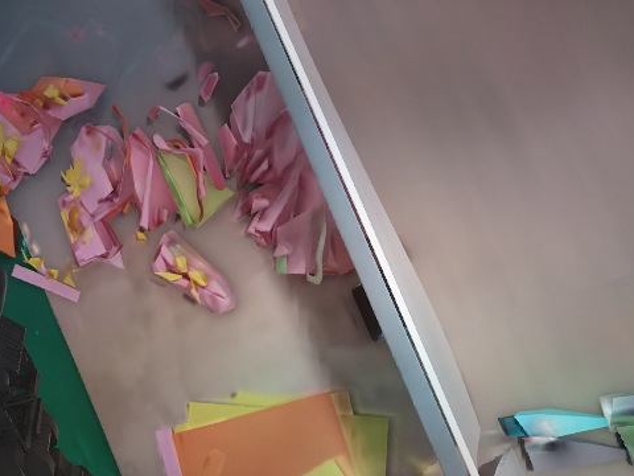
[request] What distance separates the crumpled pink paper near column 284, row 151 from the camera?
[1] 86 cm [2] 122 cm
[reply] 2
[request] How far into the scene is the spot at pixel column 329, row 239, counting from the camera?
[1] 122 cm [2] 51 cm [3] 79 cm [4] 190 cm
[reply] 1
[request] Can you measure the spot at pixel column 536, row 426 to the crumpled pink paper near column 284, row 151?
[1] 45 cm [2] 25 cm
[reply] 1
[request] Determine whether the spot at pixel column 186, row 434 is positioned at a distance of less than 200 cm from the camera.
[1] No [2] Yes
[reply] 2
